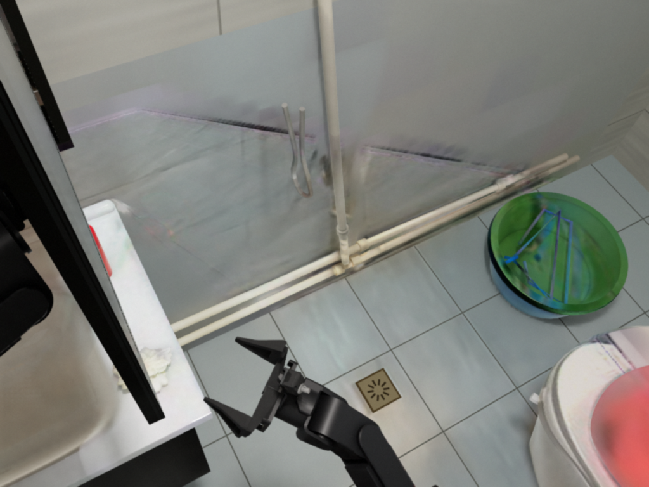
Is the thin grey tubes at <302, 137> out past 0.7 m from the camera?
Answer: yes
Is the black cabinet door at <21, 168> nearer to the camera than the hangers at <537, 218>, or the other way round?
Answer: black cabinet door
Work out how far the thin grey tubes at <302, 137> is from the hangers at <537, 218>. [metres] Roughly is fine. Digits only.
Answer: 1.2
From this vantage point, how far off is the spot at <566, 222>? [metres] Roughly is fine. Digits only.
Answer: 2.2
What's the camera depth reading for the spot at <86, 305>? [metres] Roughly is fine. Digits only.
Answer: 0.4
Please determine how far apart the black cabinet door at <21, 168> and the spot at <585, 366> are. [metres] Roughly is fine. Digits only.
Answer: 1.5
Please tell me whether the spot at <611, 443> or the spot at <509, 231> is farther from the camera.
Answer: spot at <509, 231>
